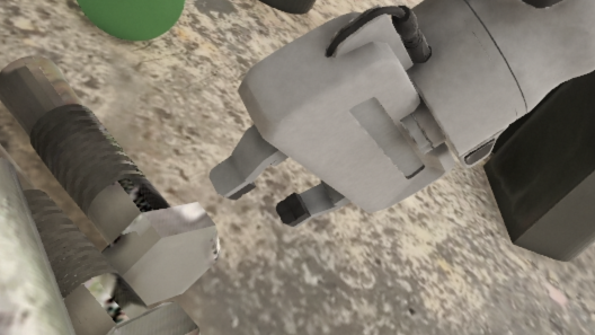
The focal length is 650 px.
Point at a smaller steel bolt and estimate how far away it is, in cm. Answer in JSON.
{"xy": [181, 253], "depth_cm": 40.6}
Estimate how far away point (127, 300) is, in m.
0.367
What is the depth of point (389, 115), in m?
0.351
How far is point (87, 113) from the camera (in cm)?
46.0
